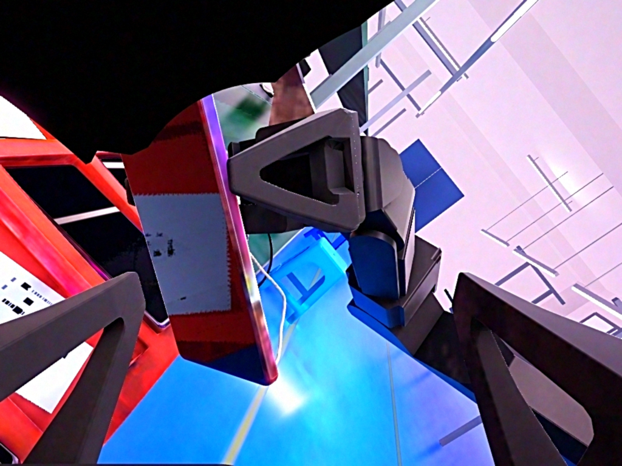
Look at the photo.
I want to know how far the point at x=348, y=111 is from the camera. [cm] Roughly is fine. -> 22 cm.
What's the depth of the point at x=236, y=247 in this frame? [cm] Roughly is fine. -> 18 cm.
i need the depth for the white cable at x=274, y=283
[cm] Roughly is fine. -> 43 cm.
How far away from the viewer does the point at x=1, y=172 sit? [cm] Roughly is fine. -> 27 cm.
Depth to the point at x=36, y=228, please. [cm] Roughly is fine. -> 27 cm.
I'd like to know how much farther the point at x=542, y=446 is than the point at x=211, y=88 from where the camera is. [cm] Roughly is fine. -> 8 cm.
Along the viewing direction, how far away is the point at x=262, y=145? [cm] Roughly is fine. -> 19 cm.
